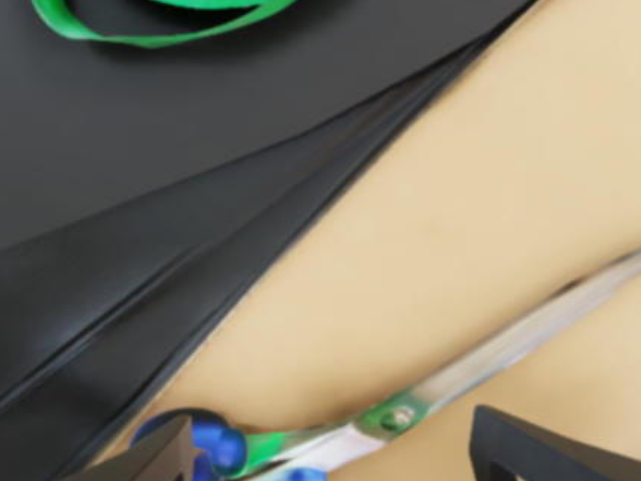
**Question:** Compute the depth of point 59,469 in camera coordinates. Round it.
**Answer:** The depth is 25 cm.

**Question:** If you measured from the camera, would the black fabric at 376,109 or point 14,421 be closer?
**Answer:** The black fabric at 376,109 is closer.

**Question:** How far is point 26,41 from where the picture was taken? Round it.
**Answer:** Depth: 17 cm.

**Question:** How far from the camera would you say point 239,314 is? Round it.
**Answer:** It's about 23 cm away.

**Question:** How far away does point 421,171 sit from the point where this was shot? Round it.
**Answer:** Point 421,171 sits about 21 cm away.

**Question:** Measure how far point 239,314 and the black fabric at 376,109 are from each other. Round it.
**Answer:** That's roughly 9 cm.

